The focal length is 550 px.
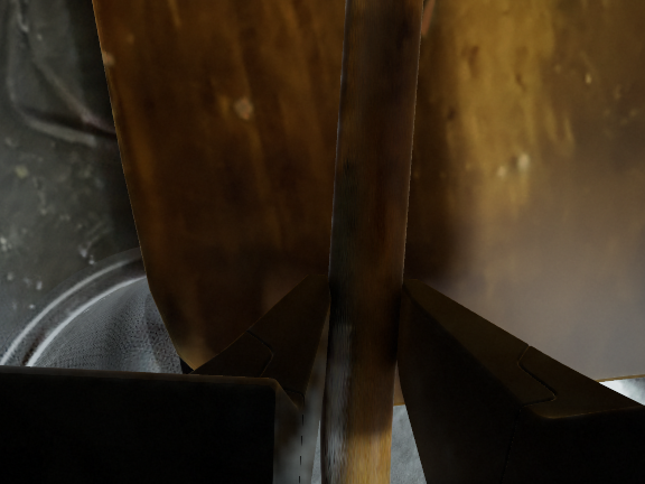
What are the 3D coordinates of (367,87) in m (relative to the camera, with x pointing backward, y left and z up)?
(-0.097, -0.008, 0.027)

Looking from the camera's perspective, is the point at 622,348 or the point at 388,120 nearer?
the point at 388,120

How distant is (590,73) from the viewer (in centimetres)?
14.6

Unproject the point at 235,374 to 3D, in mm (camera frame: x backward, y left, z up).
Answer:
(-64, 10, -16)

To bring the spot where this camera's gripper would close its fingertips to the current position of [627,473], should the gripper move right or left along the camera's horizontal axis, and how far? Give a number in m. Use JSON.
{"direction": "right", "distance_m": 0.018}

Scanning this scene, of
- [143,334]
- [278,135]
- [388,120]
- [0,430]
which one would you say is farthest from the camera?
[143,334]

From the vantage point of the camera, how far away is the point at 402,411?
0.993 ft

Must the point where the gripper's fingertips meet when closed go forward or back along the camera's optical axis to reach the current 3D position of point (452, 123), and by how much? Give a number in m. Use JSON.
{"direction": "forward", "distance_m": 0.034}

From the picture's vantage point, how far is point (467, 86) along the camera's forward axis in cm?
14.6

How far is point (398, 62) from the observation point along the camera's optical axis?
96 millimetres

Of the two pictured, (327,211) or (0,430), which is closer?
(0,430)

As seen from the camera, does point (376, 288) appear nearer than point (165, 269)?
Yes

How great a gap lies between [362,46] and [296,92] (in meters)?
0.052

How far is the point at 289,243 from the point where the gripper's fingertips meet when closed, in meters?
0.043

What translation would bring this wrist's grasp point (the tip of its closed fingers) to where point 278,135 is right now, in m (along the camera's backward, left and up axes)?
(-0.033, 0.018, 0.041)

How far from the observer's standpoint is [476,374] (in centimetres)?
7.2

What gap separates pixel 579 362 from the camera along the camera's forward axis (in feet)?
0.523

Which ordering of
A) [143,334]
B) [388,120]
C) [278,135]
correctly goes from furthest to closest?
[143,334]
[278,135]
[388,120]

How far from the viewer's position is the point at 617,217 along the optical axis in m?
0.153

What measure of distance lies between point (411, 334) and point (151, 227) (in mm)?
85

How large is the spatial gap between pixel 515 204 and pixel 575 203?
0.051ft

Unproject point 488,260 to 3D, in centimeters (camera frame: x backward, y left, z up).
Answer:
(-15.4, -4.5, -0.5)

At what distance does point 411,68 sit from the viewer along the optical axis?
0.097m

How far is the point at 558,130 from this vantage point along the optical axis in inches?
5.85

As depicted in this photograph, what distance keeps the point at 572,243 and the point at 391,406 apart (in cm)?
7.6

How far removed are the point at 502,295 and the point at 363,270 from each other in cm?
6.8

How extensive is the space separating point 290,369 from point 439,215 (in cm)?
9.5
